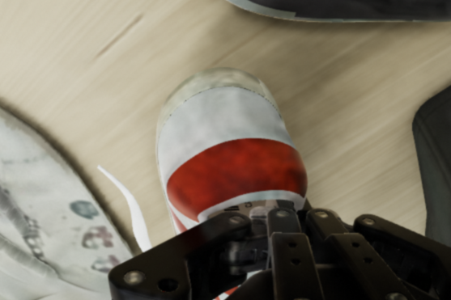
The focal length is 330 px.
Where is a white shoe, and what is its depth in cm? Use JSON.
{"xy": [202, 165], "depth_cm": 11.3}
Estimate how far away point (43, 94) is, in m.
0.192
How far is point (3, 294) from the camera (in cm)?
29.1
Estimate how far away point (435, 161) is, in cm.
19.6
